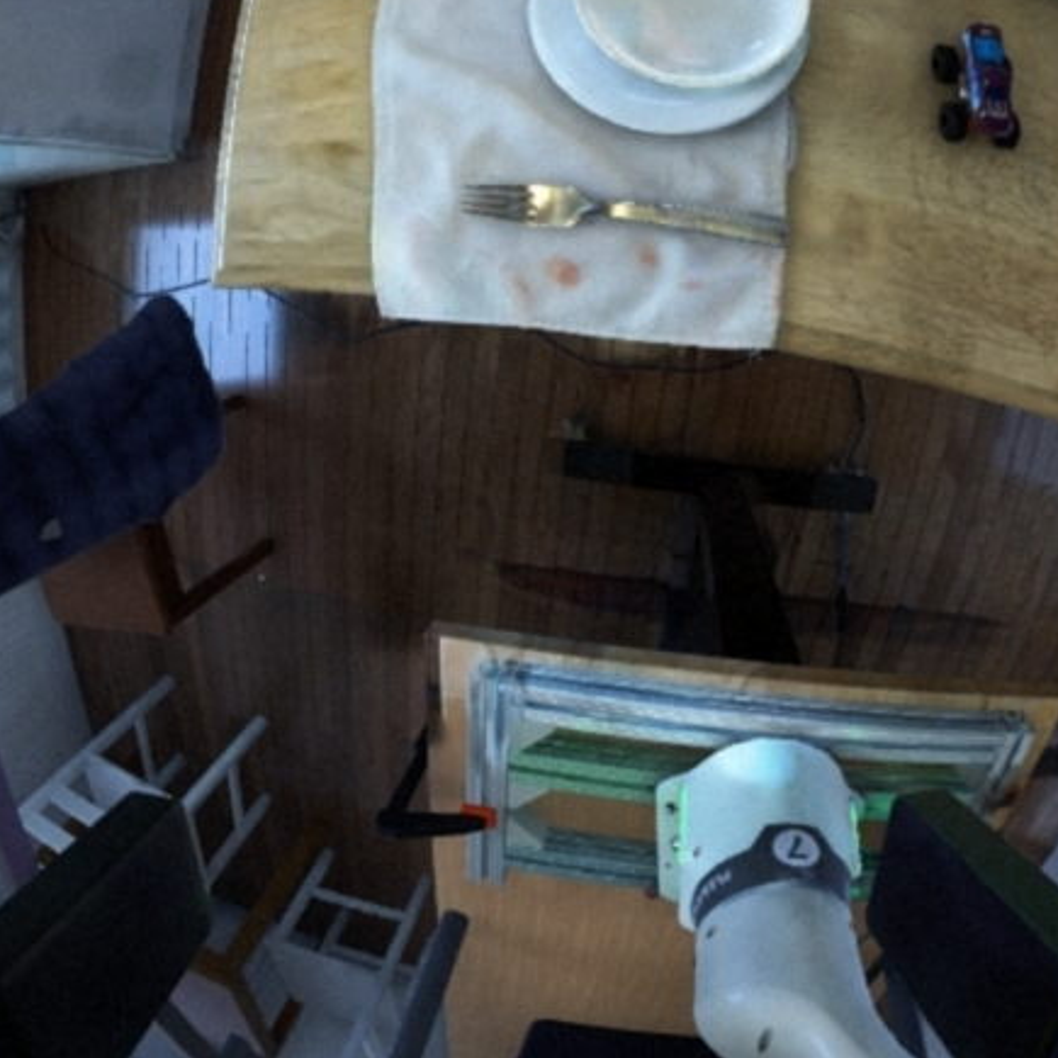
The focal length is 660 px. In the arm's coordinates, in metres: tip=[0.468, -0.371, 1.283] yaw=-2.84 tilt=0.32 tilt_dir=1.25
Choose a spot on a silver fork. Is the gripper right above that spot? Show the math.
Silver fork: pixel (743, 224)
Where the gripper would land: (661, 322)
Gap right in the image ≈ 0.057 m
Gap up in the image ≈ 0.110 m
Image right, in the arm's axes = (cos(yaw), sin(yaw)) = (cos(-2.84), sin(-2.84)) = (-0.955, -0.297)
Image up, in the arm's axes = (-sin(yaw), cos(yaw)) = (0.297, -0.955)
Move = gap right × image right + gap up × image up = 0.057 × (-0.955, -0.297) + 0.110 × (0.297, -0.955) = (-0.022, -0.122) m
Target = tip + move = (0.468, -0.371) + (-0.022, -0.122) = (0.446, -0.493) m
Distance to move = √((-0.022)² + (-0.122)²) = 0.124 m
Lined up (within 0.02 m)? 0.124 ≥ 0.02, so no
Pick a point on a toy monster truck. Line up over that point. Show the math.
Toy monster truck: pixel (993, 113)
Where the gripper would land: (661, 322)
Gap right in the image ≈ 0.211 m
Gap up in the image ≈ 0.198 m
Image right, in the arm's axes = (cos(yaw), sin(yaw)) = (cos(-2.84), sin(-2.84)) = (-0.955, -0.297)
Image up, in the arm's axes = (-sin(yaw), cos(yaw)) = (0.297, -0.955)
Move = gap right × image right + gap up × image up = 0.211 × (-0.955, -0.297) + 0.198 × (0.297, -0.955) = (-0.143, -0.252) m
Target = tip + move = (0.468, -0.371) + (-0.143, -0.252) = (0.325, -0.623) m
Distance to move = √((-0.143)² + (-0.252)²) = 0.290 m
Lined up before moving (within 0.02 m)? 0.290 ≥ 0.02, so no
